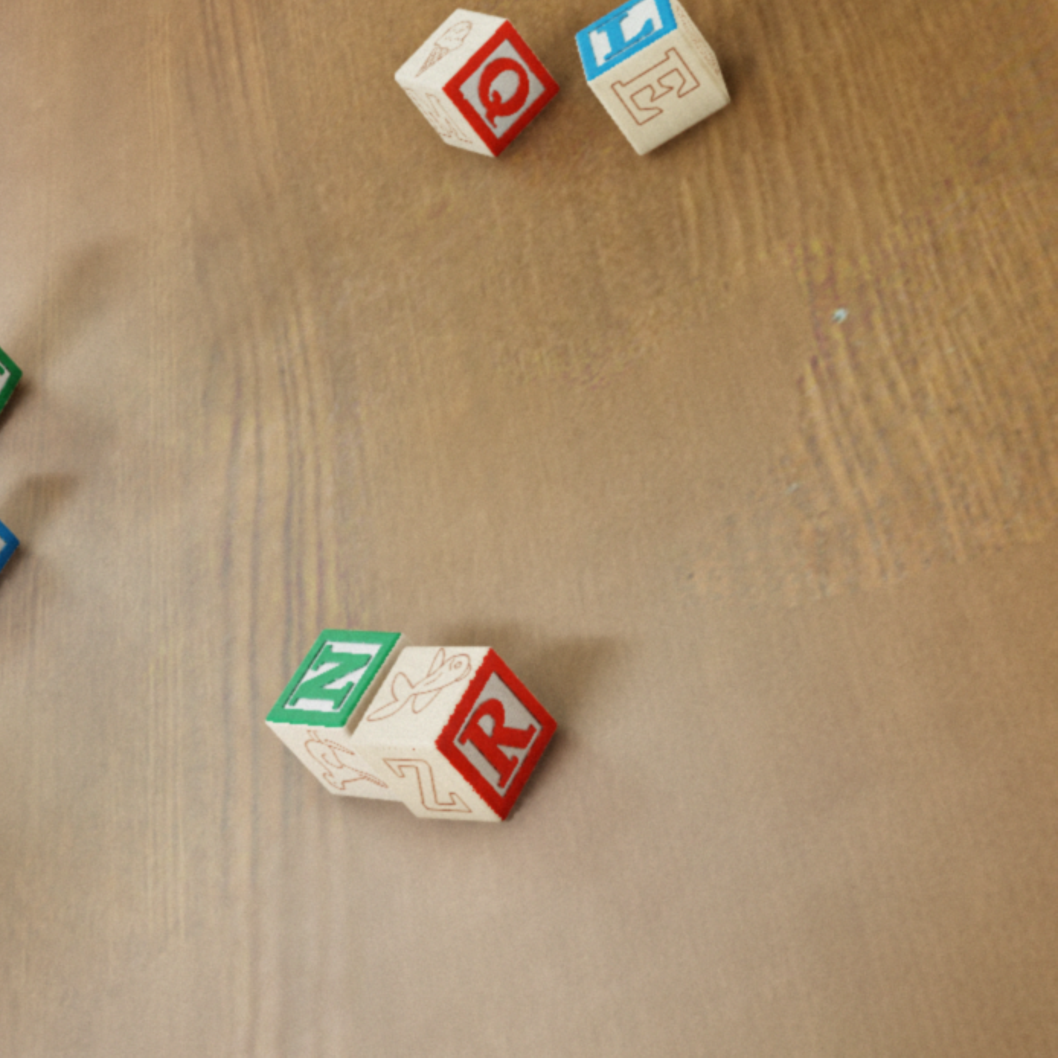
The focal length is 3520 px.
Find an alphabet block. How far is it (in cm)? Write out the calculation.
Location: (496, 78)
Edge pixels: (431, 35), (524, 128)
Span in the image = √((524 - 431)² + (128 - 35)²) = 132 px
Actual span ≈ 4.1 cm
Depth = focal length × actual span / span in the image = 3520 × 4.1 / 132 = 109.3 cm
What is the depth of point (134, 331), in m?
1.12
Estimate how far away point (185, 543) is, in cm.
100.6
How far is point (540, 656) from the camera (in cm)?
86.3
